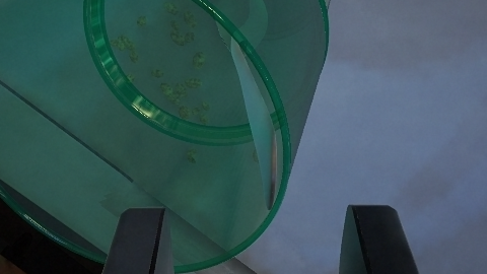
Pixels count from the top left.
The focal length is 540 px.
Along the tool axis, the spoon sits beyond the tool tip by 48 mm.
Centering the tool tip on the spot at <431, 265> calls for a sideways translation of 102 mm to the right.
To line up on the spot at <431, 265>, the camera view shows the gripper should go down.
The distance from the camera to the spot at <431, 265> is 301 mm.
